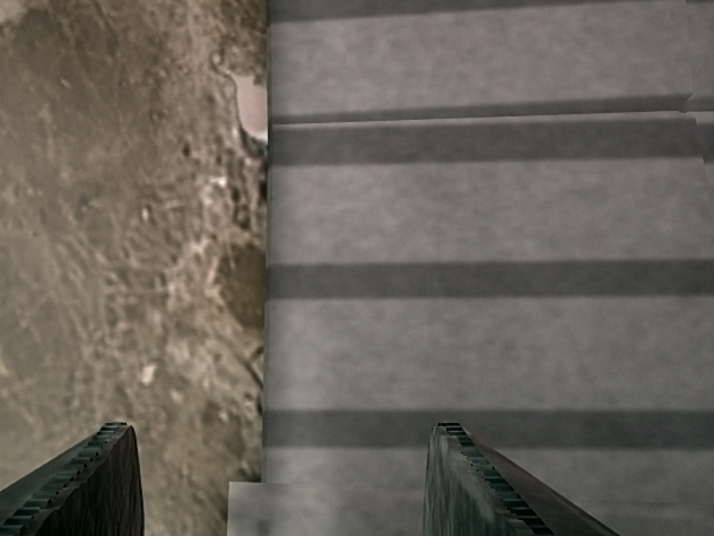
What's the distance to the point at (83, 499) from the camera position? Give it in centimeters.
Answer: It's 7.7 cm away.
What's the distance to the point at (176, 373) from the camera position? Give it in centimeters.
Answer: It's 16.6 cm away.
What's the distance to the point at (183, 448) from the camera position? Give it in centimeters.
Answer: It's 16.2 cm away.
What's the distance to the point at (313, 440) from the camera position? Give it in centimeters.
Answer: It's 15.5 cm away.
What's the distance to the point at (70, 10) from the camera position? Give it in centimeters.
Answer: It's 18.3 cm away.
